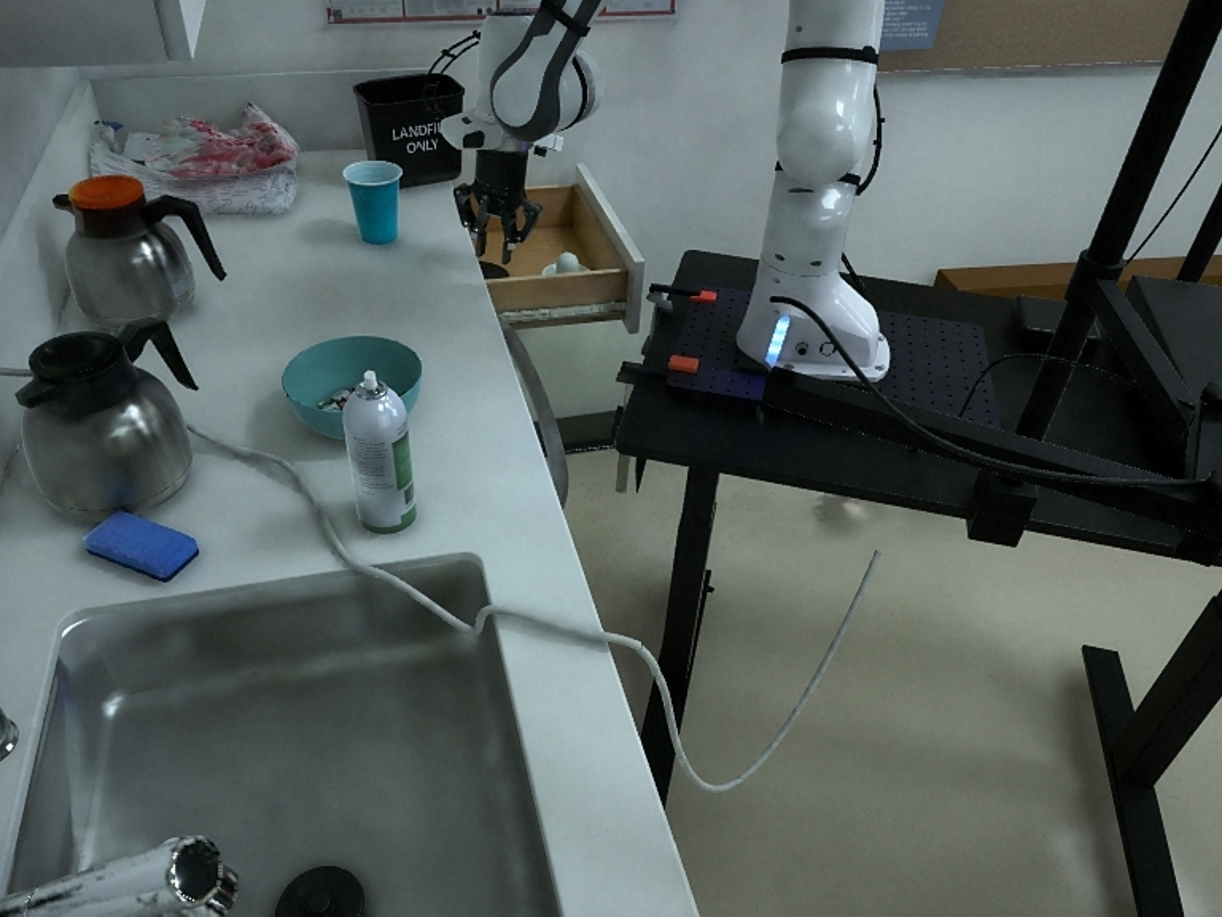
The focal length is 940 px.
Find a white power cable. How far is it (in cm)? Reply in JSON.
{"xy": [298, 476], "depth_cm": 109.6}
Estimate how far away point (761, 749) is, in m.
1.859
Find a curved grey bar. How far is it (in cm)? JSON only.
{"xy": [554, 440], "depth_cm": 131.9}
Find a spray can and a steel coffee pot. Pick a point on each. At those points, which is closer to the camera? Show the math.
Spray can: at (382, 489), depth ≈ 100.4 cm
Steel coffee pot: at (124, 255), depth ≈ 128.1 cm
Comparison: 100.4 < 128.1
Closer: spray can
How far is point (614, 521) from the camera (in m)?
2.348
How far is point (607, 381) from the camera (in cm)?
243.7
